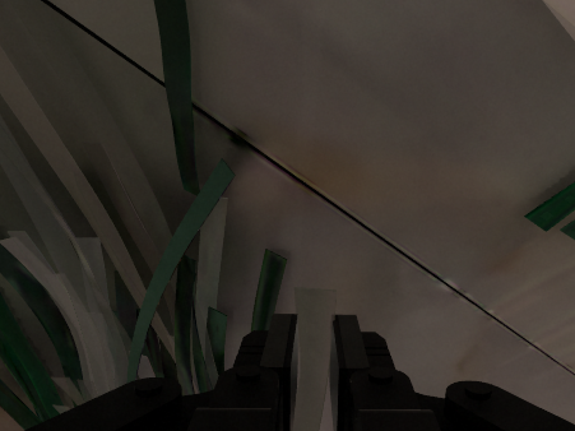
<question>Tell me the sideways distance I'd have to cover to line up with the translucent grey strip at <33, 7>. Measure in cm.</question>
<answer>8.0 cm left.</answer>
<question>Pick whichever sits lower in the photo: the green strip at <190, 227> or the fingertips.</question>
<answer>In the photo, the fingertips appear lower than the green strip at <190, 227>.</answer>
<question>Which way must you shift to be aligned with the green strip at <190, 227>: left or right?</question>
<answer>Left, I think.</answer>
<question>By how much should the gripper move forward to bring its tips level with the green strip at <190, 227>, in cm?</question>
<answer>7.0 cm forward.</answer>
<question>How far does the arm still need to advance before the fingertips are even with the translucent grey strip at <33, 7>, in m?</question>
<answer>0.041 m forward.</answer>
